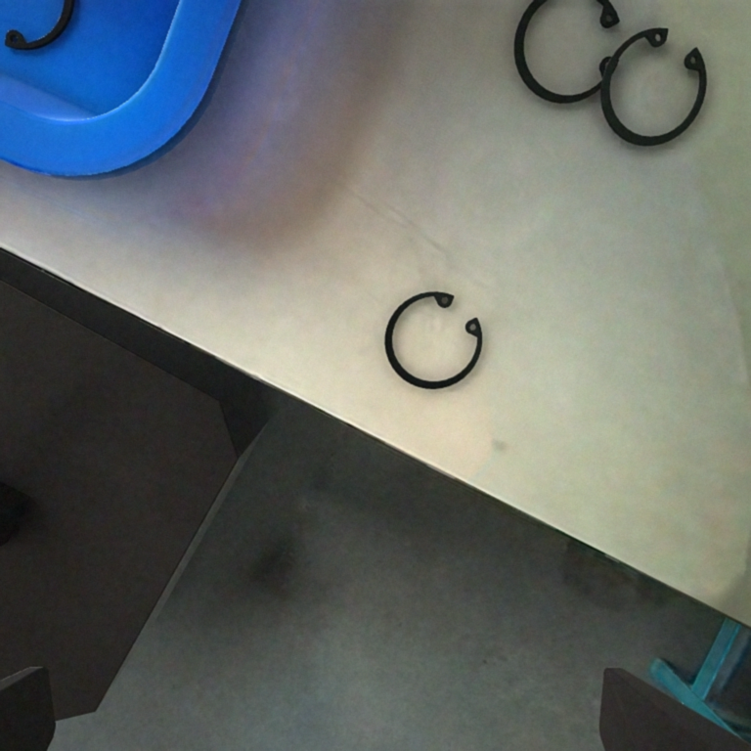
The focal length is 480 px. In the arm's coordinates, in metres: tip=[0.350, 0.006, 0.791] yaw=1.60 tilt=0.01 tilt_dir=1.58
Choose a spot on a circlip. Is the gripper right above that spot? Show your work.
Circlip: at (389, 331)
Spot straight below the gripper: (367, 330)
Error right in the image ≈ 0.015 m
Error up in the image ≈ 0.058 m
Image right, in the arm's axes = (cos(yaw), sin(yaw)) = (cos(1.60), sin(1.60)) = (-0.029, 1.000)
Image up, in the arm's axes = (-sin(yaw), cos(yaw)) = (-1.000, -0.029)
Move = error right × image right + error up × image up = 0.015 × (-0.029, 1.000) + 0.058 × (-1.000, -0.029) = (-0.058, 0.013) m
Target = tip + move = (0.350, 0.006) + (-0.058, 0.013) = (0.292, 0.019) m
Distance to move = √((-0.058)² + 0.013²) = 0.059 m
Lined up (within 0.02 m)? 0.059 ≥ 0.02, so no
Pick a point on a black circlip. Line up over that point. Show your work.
Black circlip: at (65, 19)
Spot straight below the gripper: (367, 330)
Error right in the image ≈ -0.091 m
Error up in the image ≈ 0.161 m
Image right, in the arm's axes = (cos(yaw), sin(yaw)) = (cos(1.60), sin(1.60)) = (-0.029, 1.000)
Image up, in the arm's axes = (-sin(yaw), cos(yaw)) = (-1.000, -0.029)
Move = error right × image right + error up × image up = -0.091 × (-0.029, 1.000) + 0.161 × (-1.000, -0.029) = (-0.158, -0.096) m
Target = tip + move = (0.350, 0.006) + (-0.158, -0.096) = (0.192, -0.090) m
Distance to move = √((-0.158)² + (-0.096)²) = 0.185 m
Lined up to begin with (within 0.02 m)? 0.185 ≥ 0.02, so no
